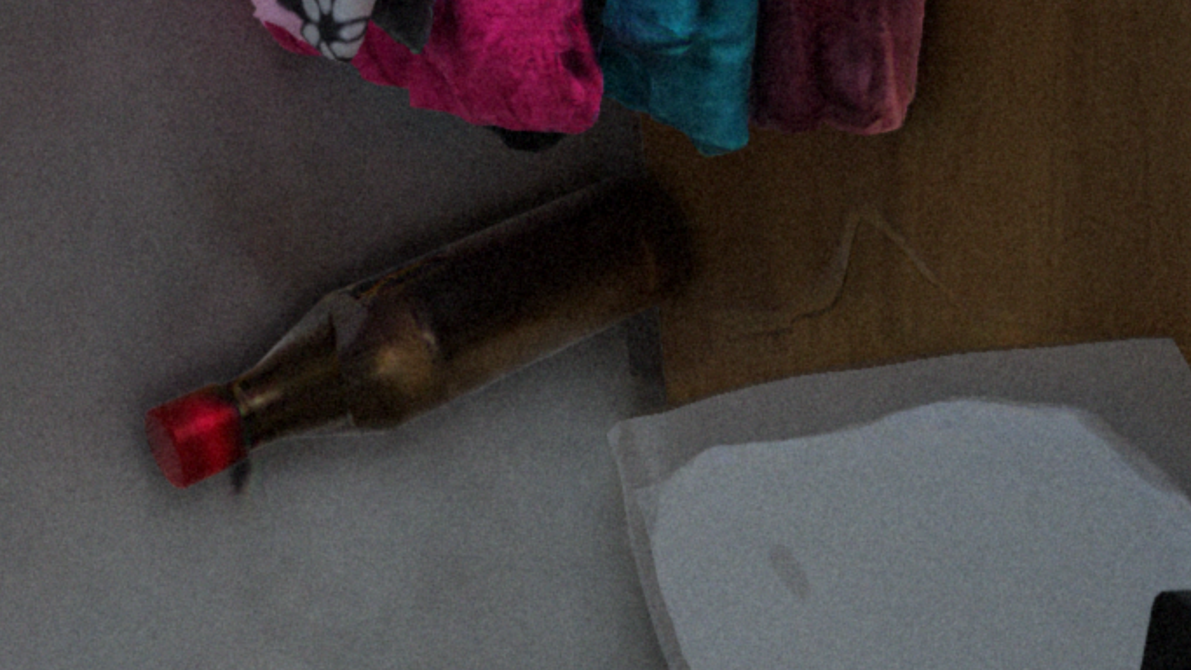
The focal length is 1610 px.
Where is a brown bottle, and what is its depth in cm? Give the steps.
Location: (553, 285)
Opposite edges: (425, 253), (484, 385)
Size in the image = √((484 − 425)² + (385 − 253)²) = 145 px
Real size ≈ 5.6 cm
Depth = focal length × real size ÷ size in the image = 1610 × 5.6 ÷ 145 = 62.2 cm
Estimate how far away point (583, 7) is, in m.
0.466
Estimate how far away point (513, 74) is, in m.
0.461
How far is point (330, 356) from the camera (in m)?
0.586
